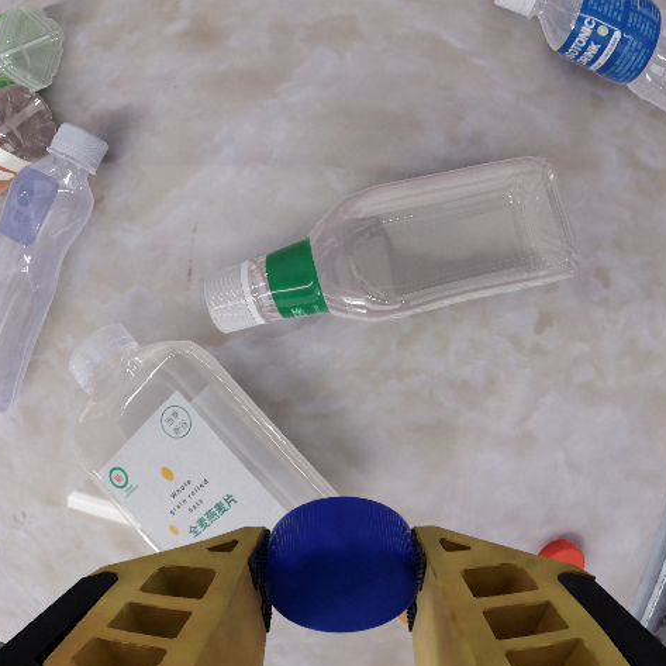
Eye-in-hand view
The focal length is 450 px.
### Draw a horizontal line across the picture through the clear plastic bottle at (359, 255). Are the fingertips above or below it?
below

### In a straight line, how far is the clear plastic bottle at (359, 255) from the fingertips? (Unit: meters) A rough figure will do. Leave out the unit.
0.12

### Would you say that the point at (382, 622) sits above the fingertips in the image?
no

